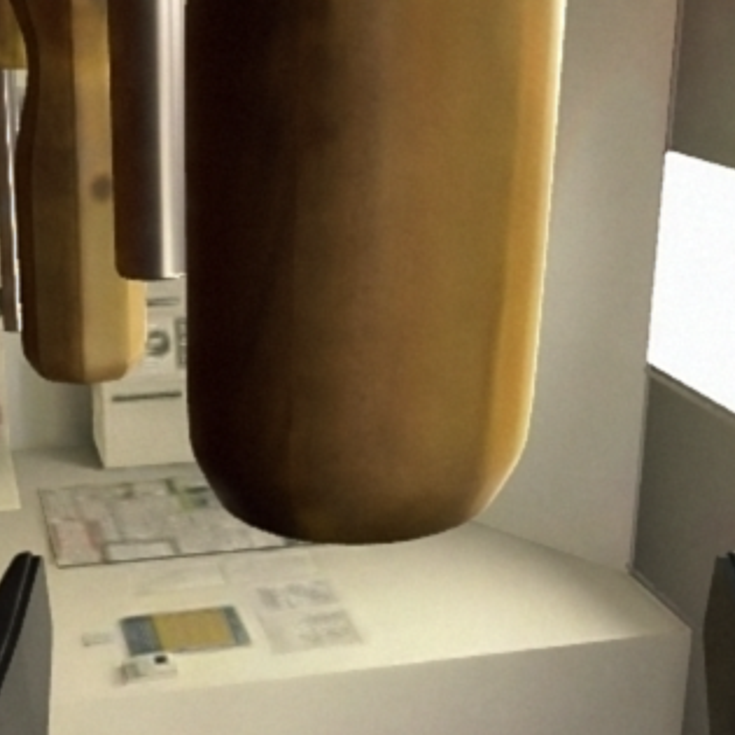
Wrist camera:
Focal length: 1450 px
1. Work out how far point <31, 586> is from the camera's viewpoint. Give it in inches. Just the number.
6
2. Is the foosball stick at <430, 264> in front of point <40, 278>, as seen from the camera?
yes
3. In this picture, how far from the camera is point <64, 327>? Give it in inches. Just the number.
17
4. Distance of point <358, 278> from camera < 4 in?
no
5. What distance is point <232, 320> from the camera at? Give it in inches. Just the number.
5
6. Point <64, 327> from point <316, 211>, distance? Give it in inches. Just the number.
12
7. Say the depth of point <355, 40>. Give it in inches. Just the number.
5
